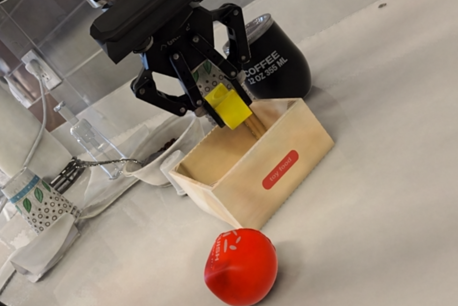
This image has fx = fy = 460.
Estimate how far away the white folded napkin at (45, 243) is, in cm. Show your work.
Physical size ≈ 5.5 cm
Opposite edges: (38, 235), (59, 259)
Size in pixels = √((59 - 38)² + (259 - 235)²) = 32 px
Depth = focal length × physical size / size in pixels = 460 × 5.5 / 32 = 79.1 cm
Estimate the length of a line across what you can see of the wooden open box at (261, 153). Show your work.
Physical size ≈ 16.4 cm
Opposite edges: (203, 210), (309, 108)
Size in pixels = √((309 - 203)² + (210 - 108)²) = 147 px
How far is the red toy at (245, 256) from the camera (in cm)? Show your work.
Physical size ≈ 6.0 cm
Opposite edges: (227, 304), (256, 230)
Size in pixels = √((256 - 227)² + (304 - 230)²) = 79 px
Depth = focal length × physical size / size in pixels = 460 × 6.0 / 79 = 34.9 cm
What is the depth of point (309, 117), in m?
0.470
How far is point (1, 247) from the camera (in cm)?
112.4
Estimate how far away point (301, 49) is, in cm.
80.5
